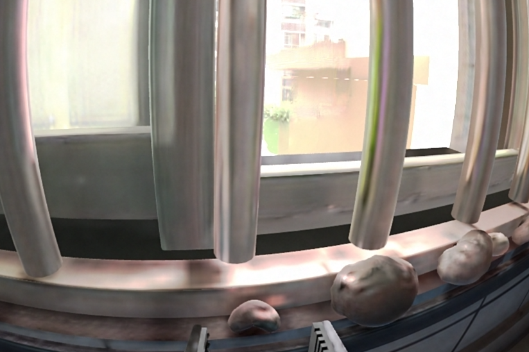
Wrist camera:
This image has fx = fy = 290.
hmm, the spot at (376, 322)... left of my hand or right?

right

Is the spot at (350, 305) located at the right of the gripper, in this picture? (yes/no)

yes

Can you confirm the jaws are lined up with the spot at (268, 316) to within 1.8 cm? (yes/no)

yes

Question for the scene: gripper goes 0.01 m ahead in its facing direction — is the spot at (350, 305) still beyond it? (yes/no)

yes

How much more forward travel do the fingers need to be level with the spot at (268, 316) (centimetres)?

3.0 cm

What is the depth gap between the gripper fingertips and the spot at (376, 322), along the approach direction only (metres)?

0.019 m

